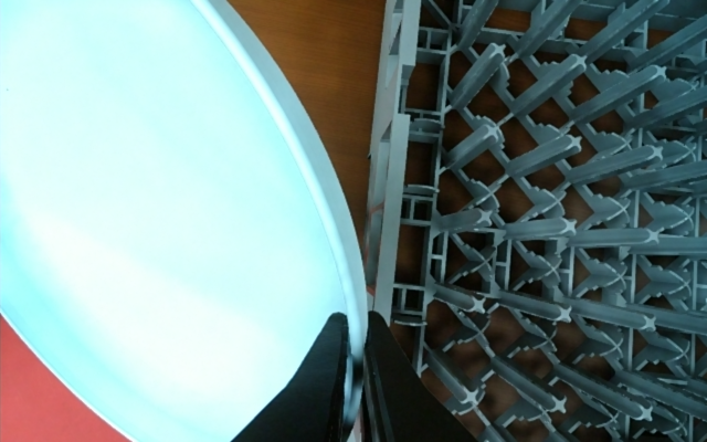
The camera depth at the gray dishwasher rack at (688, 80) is 321 mm.
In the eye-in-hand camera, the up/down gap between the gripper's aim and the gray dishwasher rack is 27 mm up.
